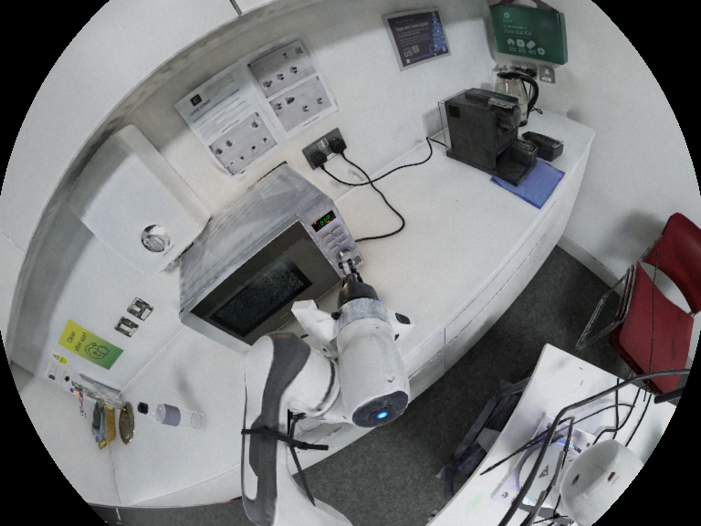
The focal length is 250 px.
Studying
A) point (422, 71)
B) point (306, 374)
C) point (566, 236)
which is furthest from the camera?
point (566, 236)

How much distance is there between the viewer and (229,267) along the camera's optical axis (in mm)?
477

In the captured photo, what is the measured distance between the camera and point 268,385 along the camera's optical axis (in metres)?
0.239

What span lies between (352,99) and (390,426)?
59.57 inches

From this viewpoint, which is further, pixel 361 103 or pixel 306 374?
pixel 361 103

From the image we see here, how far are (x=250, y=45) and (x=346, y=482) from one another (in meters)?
1.903

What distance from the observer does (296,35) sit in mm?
463

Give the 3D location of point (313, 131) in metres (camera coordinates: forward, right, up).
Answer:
(0.685, -0.115, 0.408)

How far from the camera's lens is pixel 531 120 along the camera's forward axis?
2.646ft

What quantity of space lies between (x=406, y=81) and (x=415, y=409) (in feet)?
5.021

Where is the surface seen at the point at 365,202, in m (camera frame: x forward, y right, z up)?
(0.829, 0.052, 0.209)

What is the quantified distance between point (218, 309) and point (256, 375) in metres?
0.308

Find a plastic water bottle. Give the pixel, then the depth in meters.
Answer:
(177,418), 0.454 meters

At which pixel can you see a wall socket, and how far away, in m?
(310, 148), 0.713 m

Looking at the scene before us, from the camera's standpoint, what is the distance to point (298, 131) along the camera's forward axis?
2.162 ft

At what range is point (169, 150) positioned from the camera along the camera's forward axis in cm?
48.2

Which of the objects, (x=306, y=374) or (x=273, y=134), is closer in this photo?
(x=306, y=374)

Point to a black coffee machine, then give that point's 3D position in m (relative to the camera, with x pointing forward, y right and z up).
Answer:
[477,123], at (0.588, 0.383, 0.419)

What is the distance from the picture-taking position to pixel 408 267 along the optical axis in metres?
0.622

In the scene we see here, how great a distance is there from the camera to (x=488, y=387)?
1056 mm

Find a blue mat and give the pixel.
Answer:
[548,173]
